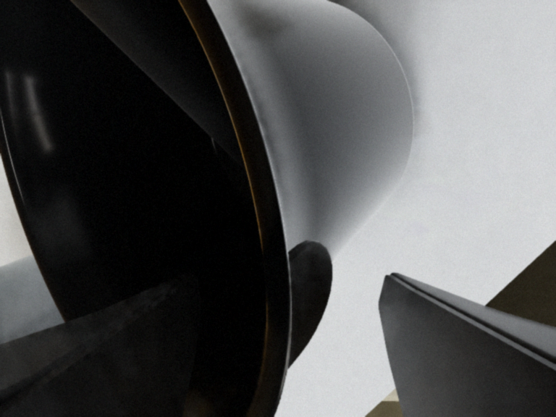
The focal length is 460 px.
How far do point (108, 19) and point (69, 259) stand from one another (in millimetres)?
117

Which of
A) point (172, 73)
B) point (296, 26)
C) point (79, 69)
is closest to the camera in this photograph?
point (296, 26)

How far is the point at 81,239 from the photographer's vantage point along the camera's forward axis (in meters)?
0.22

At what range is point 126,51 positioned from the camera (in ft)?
0.54

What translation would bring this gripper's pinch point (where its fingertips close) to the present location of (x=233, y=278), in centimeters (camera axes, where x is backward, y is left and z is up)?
(-12.5, 2.5, -1.7)

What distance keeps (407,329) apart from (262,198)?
35 mm

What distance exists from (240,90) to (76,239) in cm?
16.8

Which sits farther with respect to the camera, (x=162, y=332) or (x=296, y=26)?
(x=296, y=26)

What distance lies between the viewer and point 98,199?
225 millimetres

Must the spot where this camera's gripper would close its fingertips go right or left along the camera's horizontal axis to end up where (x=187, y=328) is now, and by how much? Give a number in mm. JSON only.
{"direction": "left", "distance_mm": 20}

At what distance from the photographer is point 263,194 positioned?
0.264ft

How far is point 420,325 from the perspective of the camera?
7.6cm

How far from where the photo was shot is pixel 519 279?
493 millimetres

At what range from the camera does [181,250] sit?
0.782ft

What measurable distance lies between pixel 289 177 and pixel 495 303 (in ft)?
1.40

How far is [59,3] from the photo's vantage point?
6.62 inches

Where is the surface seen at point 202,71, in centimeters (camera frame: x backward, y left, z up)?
(-18.4, 3.0, 5.5)

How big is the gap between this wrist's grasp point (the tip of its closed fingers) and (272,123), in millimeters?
38

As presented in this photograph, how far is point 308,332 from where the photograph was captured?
101 mm

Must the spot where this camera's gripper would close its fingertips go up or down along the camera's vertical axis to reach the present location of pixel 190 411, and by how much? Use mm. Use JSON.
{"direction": "down", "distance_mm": 49}

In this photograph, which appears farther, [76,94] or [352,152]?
[76,94]

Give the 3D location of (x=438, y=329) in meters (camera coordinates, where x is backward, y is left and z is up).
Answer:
(-0.068, -0.024, -0.018)

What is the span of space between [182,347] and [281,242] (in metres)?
0.03

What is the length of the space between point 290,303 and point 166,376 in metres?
0.03

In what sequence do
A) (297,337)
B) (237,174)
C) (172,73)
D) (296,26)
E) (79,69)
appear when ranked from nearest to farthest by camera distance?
1. (297,337)
2. (296,26)
3. (172,73)
4. (79,69)
5. (237,174)

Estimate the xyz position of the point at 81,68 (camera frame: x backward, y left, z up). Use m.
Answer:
(-0.200, 0.086, 0.061)

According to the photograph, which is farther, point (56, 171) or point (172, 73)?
point (56, 171)
